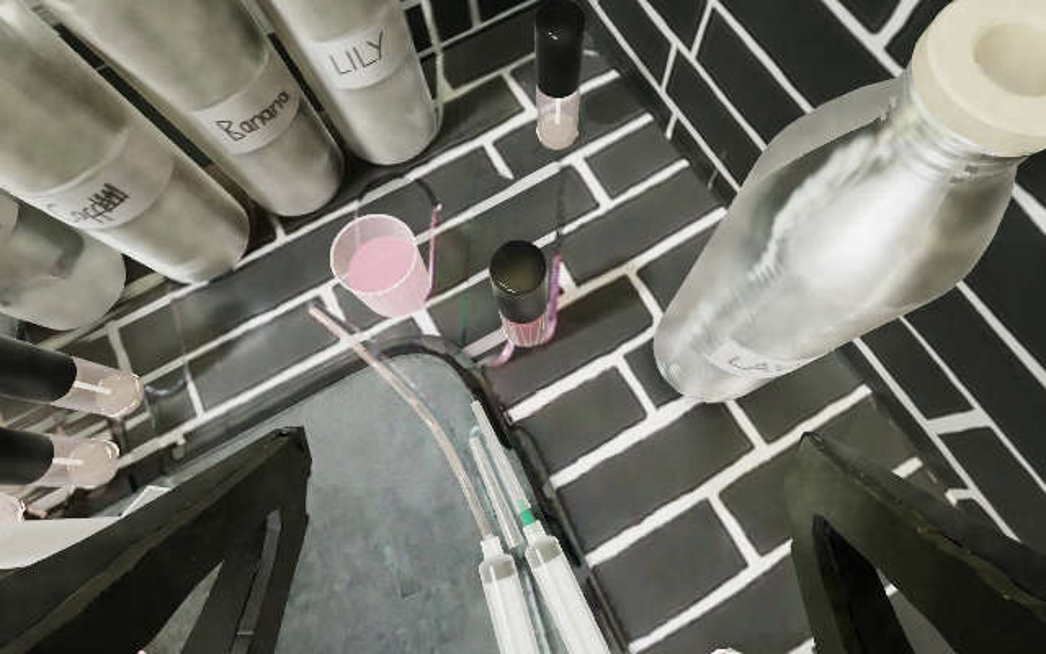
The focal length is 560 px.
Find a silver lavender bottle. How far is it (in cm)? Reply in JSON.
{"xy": [917, 221], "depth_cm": 12.7}
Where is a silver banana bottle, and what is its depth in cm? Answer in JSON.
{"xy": [174, 61], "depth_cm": 21.9}
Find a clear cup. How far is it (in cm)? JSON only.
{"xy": [379, 259], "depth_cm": 30.8}
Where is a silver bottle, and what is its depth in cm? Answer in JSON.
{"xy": [61, 100], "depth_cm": 20.8}
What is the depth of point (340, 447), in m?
0.298
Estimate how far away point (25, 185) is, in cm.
22.2
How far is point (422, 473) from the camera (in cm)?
29.2
